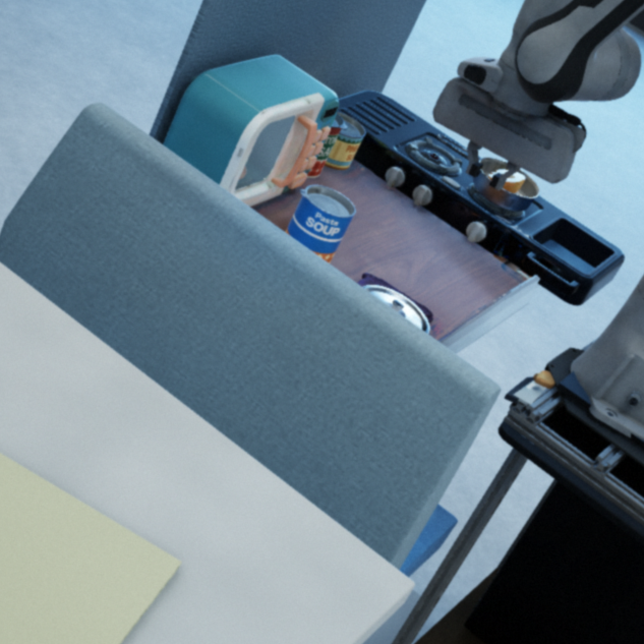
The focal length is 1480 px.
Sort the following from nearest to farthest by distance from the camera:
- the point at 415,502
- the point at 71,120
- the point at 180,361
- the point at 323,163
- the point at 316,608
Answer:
the point at 316,608 → the point at 415,502 → the point at 180,361 → the point at 323,163 → the point at 71,120

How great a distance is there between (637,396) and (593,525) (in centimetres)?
35.2

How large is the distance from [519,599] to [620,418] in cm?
47.8

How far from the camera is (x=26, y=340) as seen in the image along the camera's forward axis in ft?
4.580

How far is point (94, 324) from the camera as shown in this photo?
1.737 m

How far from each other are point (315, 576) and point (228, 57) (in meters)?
0.785

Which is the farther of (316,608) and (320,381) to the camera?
(320,381)

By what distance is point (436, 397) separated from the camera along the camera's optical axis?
1533 mm

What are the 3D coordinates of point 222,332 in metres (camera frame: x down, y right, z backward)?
(0.011, -0.111, -1.645)

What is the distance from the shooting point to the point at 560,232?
2.156 metres

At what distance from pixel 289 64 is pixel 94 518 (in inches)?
33.15

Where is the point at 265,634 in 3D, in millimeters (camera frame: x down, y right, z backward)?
(254, -46, -1204)

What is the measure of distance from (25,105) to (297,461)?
195.7cm

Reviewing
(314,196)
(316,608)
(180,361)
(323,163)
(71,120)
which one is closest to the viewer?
(316,608)

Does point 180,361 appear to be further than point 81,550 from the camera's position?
Yes

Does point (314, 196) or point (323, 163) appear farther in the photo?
point (323, 163)

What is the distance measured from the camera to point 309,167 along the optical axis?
1934 millimetres

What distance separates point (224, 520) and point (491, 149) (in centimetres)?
84.3

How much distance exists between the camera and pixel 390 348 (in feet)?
5.071

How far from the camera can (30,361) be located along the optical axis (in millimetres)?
1371

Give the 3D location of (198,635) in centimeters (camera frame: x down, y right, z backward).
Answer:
(24.8, -9.8, -117.2)

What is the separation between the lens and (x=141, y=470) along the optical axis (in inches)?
51.56

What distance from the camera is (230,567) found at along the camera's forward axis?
1.254m
